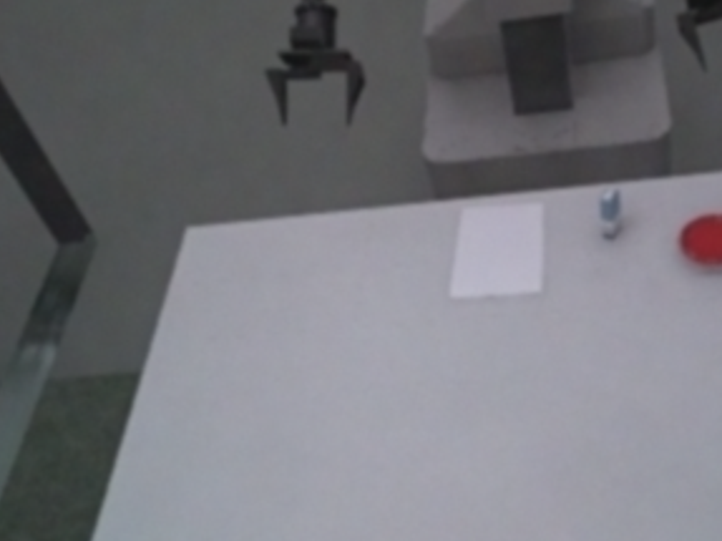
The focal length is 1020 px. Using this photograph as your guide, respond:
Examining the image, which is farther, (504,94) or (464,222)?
(504,94)

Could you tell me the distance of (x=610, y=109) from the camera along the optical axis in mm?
2046

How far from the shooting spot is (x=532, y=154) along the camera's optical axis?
2.015 m

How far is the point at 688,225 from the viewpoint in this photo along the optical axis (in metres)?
1.113

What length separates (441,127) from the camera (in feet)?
7.001

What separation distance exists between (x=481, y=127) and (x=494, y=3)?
279 millimetres

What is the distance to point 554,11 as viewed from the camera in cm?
190.3

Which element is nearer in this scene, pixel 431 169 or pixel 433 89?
pixel 431 169

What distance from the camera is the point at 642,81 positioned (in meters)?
2.083

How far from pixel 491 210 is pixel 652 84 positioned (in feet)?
3.282

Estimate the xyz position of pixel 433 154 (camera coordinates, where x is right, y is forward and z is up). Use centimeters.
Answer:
(14.8, 208.0, 23.5)

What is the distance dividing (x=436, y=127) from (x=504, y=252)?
1.005 metres

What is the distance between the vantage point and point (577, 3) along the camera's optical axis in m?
2.088

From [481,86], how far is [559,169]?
0.287 m

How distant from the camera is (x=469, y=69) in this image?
7.272ft

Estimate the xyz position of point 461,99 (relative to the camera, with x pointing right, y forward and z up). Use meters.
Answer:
(0.215, 2.183, 0.365)

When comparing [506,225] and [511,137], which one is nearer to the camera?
[506,225]
